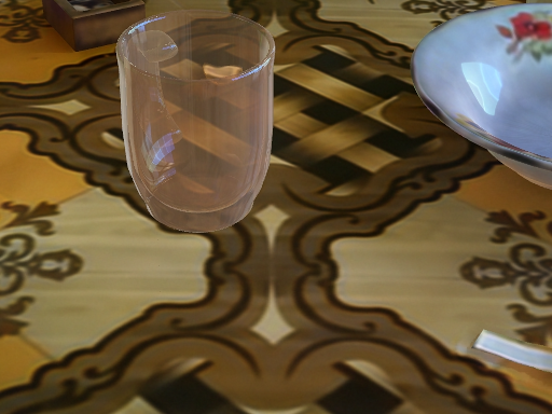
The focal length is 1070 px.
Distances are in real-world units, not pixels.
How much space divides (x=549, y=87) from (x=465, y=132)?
0.433 feet

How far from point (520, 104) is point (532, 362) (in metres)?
0.210

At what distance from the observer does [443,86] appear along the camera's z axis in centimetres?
57.9

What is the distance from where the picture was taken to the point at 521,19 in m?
0.643

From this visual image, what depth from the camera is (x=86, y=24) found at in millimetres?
687

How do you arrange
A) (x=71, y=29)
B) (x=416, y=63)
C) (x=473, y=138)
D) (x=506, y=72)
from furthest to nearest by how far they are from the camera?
(x=71, y=29), (x=506, y=72), (x=416, y=63), (x=473, y=138)

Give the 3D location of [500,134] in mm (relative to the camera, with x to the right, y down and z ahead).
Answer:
(127, -41, 601)

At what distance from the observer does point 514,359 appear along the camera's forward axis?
466 millimetres

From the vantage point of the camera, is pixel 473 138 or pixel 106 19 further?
pixel 106 19

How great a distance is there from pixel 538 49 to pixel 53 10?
0.316 m

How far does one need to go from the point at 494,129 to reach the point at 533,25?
0.272ft

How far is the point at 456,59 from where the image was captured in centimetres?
60.9

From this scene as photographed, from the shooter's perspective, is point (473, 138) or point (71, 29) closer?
point (473, 138)

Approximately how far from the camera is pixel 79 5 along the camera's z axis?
0.718 meters

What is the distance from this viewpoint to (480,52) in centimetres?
62.3

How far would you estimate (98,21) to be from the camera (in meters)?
0.690

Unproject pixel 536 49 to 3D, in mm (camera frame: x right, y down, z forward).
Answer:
(156, -94, 637)
